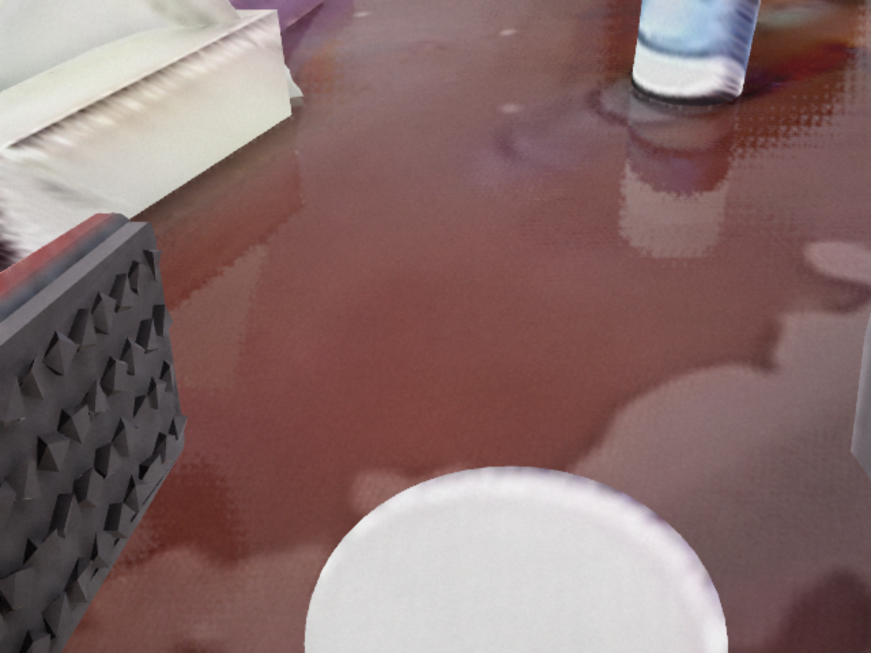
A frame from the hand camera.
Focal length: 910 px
<question>how far forward must the claw go to be level with point <72, 78>
Use centimeters. Just the number.</question>
<answer>21.0</answer>
<question>how far forward must the claw go to be level with point <679, 56>
Use centimeters. Just the number.</question>
<answer>28.2</answer>
<question>how far forward must the claw go to be level with point <132, 161>
Use centimeters. Just the number.</question>
<answer>20.5</answer>
<question>Are the gripper and point <679, 56> aligned to within 3 centimeters? Return a boolean.</question>
<answer>False</answer>
<question>Would you say point <132, 161> is left or right of the gripper?</question>
<answer>left</answer>
<question>teleop check: sideways distance from claw to point <72, 78> in centimeters?</question>
<answer>13.6 to the left</answer>
